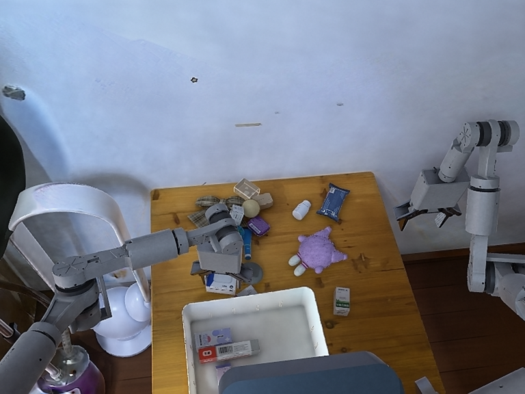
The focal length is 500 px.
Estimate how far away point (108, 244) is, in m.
1.661
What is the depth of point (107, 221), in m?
1.115
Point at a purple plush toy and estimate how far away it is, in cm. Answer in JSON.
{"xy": [311, 256], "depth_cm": 128.0}
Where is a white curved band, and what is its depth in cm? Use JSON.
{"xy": [87, 196], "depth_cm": 108.1}
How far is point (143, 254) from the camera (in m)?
0.881
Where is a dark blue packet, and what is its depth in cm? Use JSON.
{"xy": [332, 203], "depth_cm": 140.2}
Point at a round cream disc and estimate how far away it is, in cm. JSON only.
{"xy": [250, 207], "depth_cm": 137.2}
